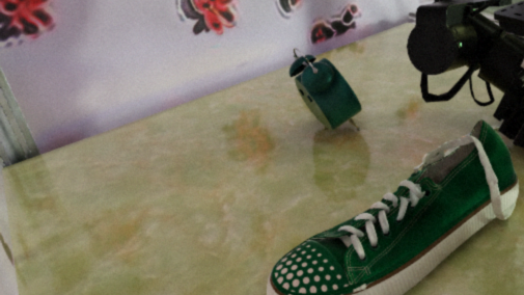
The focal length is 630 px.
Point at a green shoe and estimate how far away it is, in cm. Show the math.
Location: (385, 271)
Edge pixels: (363, 212), (411, 288)
Span in the image = sqrt((411 - 363)^2 + (288 - 212)^2) = 90 px
Actual span: about 7.5 cm
Distance = focal length * actual span / span in the image = 630 * 7.5 / 90 = 52.5 cm
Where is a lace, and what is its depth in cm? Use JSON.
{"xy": [453, 143], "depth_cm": 57.3}
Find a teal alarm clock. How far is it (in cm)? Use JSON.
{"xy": [340, 100], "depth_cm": 75.8}
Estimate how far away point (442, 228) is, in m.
0.534
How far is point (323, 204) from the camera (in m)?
0.659
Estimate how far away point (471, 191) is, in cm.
56.0
